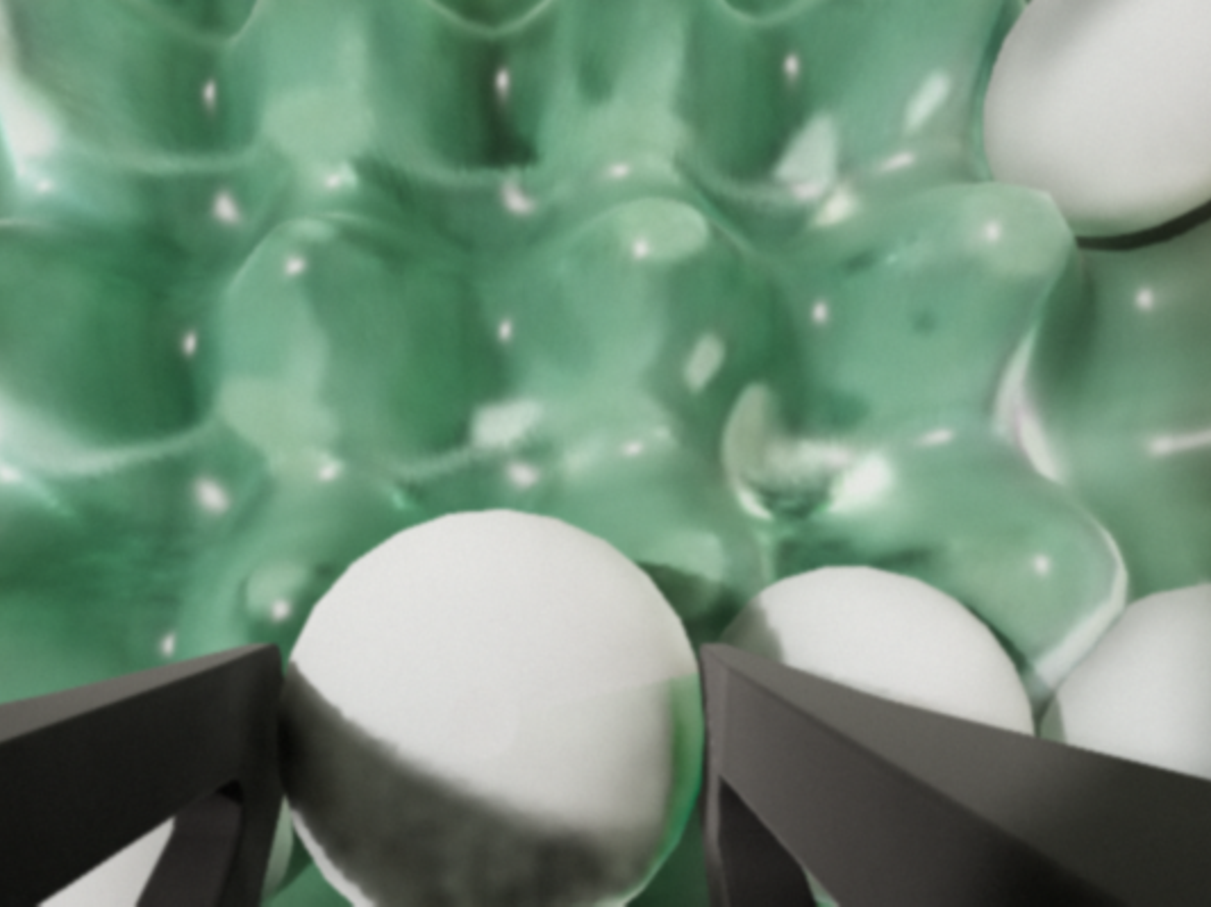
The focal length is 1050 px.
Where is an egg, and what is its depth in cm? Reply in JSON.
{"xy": [446, 742], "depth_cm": 8.2}
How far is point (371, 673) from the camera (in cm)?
8.6
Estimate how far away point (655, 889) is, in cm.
12.8
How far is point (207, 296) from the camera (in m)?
0.173
